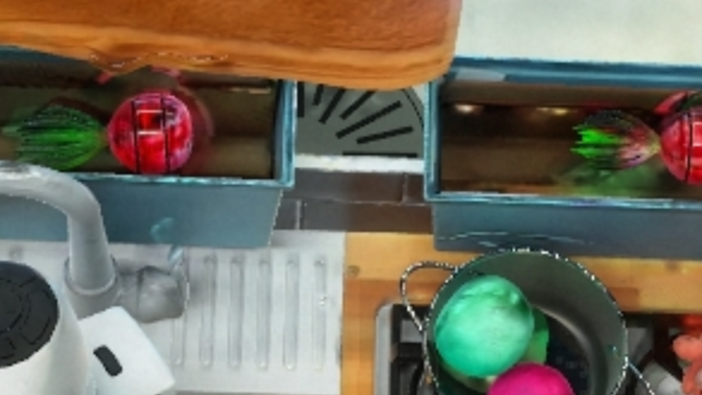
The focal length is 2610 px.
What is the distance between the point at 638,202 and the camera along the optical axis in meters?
1.61

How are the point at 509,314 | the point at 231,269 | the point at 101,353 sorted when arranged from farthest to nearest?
the point at 231,269, the point at 509,314, the point at 101,353

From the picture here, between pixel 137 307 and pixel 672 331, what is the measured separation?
0.35 m

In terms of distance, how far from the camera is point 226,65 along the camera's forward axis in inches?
55.05

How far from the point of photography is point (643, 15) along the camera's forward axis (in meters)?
2.50

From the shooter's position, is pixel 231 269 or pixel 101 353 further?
pixel 231 269

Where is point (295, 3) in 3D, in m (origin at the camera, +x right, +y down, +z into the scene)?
(-0.028, -0.099, 1.345)

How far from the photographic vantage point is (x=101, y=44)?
139.2 centimetres

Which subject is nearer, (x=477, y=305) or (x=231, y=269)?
(x=477, y=305)

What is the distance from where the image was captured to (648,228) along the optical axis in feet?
5.42

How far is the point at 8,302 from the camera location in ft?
4.53

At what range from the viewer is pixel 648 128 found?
5.425 feet

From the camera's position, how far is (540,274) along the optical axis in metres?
1.68

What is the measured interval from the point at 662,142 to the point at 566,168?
6.6 cm

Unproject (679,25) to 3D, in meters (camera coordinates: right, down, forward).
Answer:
(0.315, -0.166, 2.501)

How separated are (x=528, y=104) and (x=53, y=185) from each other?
0.32m

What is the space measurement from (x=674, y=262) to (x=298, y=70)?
0.46 m
